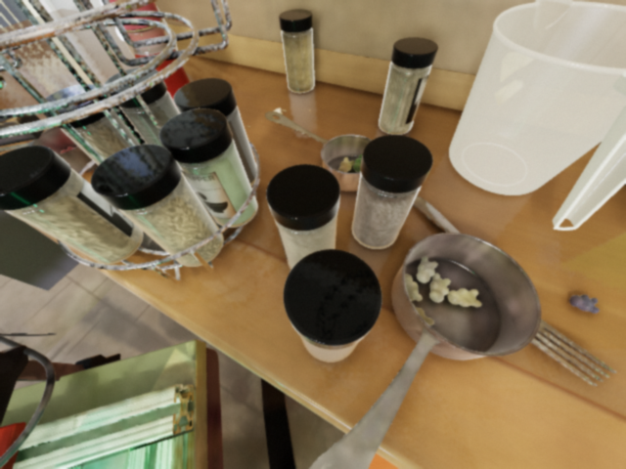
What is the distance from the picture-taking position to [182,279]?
21.2cm

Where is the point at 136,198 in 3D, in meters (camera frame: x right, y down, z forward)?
(-0.097, -0.020, 0.130)

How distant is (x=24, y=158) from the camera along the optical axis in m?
0.147

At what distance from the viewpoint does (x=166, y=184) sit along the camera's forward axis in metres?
0.138

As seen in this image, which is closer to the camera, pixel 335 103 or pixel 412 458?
pixel 412 458

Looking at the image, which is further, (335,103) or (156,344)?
(156,344)

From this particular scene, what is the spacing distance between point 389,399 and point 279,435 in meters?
0.815

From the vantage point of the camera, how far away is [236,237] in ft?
0.767

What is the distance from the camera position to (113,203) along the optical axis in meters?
0.132

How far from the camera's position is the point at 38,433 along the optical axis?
0.209 m

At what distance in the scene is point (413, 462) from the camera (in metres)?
0.141

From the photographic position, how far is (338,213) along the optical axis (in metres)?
0.244

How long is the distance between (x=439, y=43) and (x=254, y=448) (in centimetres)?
116.8

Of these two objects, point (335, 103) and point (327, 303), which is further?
point (335, 103)

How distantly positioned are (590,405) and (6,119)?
1.519 ft

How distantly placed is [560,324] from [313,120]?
334mm

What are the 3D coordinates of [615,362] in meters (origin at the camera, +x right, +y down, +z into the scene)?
(0.209, 0.088, 0.164)
